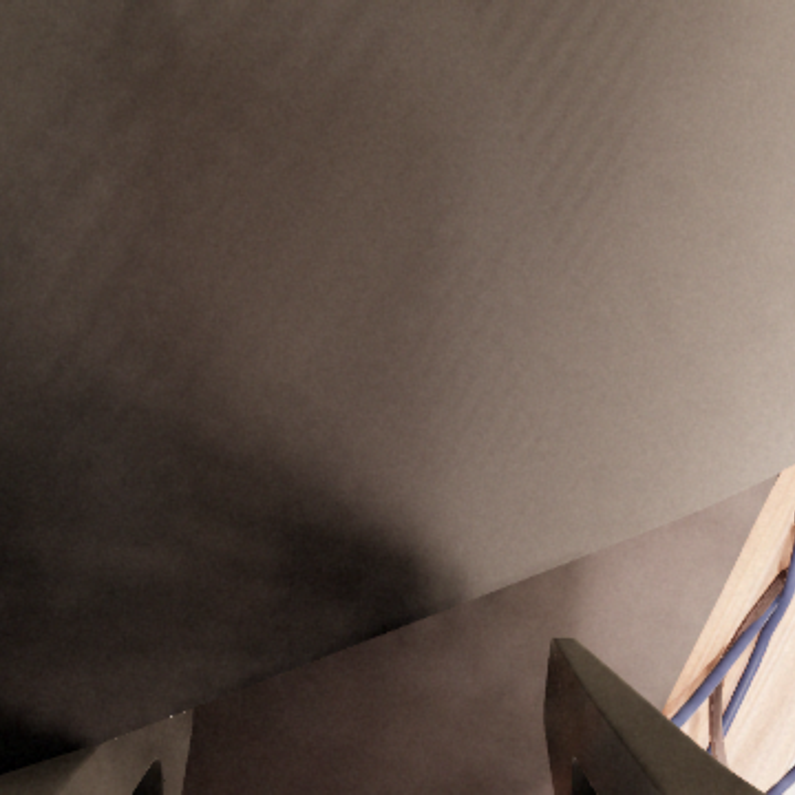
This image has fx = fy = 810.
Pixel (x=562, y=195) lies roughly 6.5cm from the fingertips.
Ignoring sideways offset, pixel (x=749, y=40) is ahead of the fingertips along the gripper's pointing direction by 3.5cm.
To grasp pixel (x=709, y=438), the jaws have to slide right.
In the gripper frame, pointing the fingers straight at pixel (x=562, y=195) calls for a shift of 2.2cm to the right and 6.0cm up.
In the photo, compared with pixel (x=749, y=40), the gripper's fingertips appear lower.
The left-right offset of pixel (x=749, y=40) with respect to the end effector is 5.0cm to the right.
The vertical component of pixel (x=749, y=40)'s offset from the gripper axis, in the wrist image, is 7.6cm up.
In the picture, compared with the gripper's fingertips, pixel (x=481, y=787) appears lower.
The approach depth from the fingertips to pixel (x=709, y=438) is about 4.0cm.
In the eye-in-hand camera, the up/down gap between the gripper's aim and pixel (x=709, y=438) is 1.5cm up.
